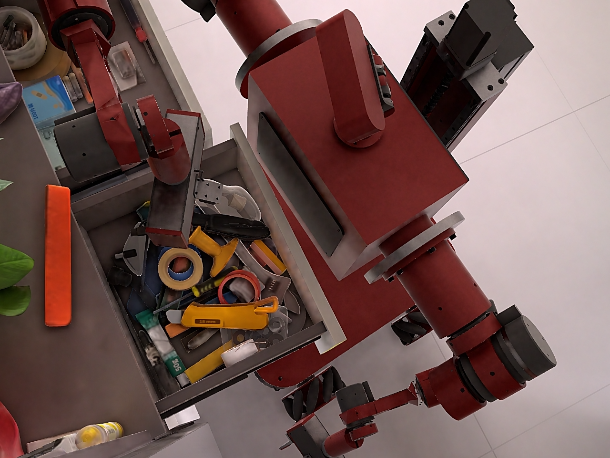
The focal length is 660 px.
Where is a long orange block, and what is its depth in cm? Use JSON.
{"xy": [55, 307], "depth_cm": 93.9}
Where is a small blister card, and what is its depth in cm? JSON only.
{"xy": [124, 61], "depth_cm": 121.2}
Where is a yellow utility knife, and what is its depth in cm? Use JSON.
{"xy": [250, 314], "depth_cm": 107.3}
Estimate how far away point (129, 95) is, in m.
1.213
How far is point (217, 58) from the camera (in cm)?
217.2
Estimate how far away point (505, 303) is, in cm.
205.2
